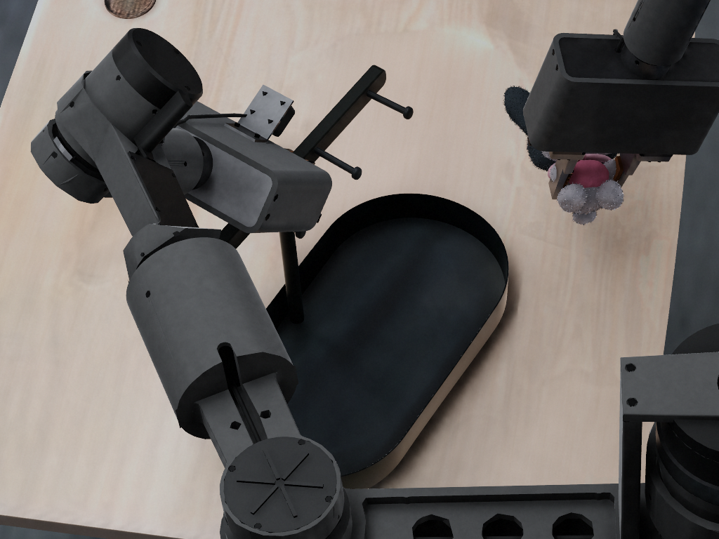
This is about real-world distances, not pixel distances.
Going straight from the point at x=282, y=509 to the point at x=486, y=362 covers 0.62m.
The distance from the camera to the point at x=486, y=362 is 1.77m.
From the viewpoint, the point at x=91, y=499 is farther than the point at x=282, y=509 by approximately 0.53m.
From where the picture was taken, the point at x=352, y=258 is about 1.83m away.
